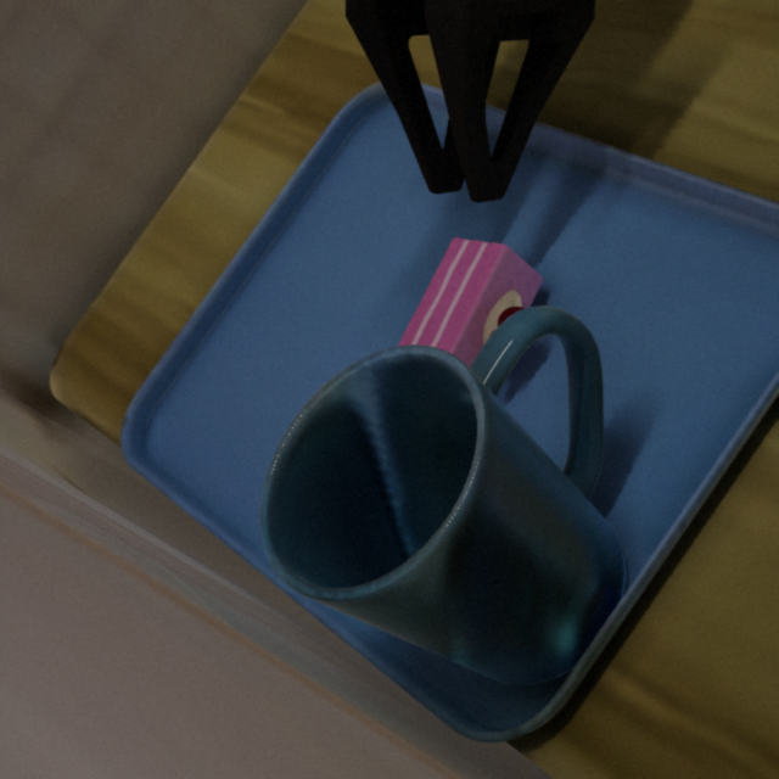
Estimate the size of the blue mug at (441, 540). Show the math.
Actual size ≈ 10.2 cm
Edge pixels: (419, 344), (456, 663)
Size in pixels = √((456 − 419)² + (663 − 344)²) = 321 px
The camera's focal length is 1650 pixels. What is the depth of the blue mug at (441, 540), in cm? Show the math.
Depth = focal length × actual size / size in pixels = 1650 × 10.2 / 321 = 52.4 cm
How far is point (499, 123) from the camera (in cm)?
69.9
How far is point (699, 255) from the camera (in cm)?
60.1
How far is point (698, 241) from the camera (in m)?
0.605
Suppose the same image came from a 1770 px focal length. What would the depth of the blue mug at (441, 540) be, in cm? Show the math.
Depth = focal length × actual size / size in pixels = 1770 × 10.2 / 321 = 56.2 cm
